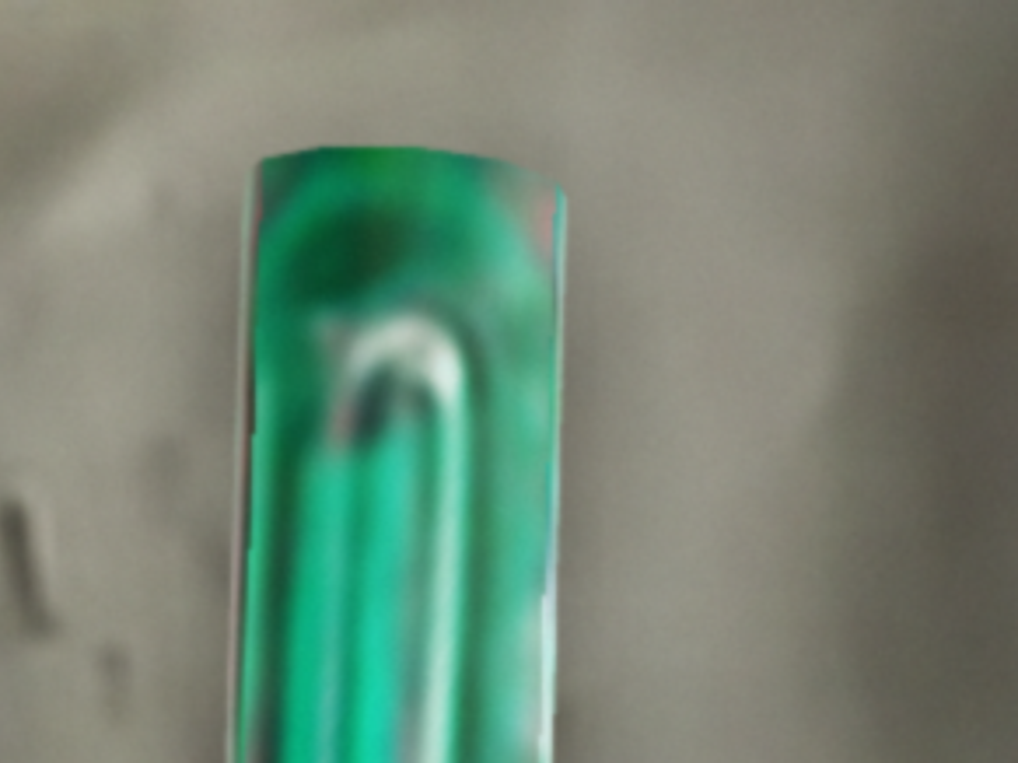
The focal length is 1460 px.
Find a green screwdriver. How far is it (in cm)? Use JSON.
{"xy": [439, 533], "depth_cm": 9.9}
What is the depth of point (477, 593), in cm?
10.0
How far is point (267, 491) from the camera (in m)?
0.103
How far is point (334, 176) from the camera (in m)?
0.100
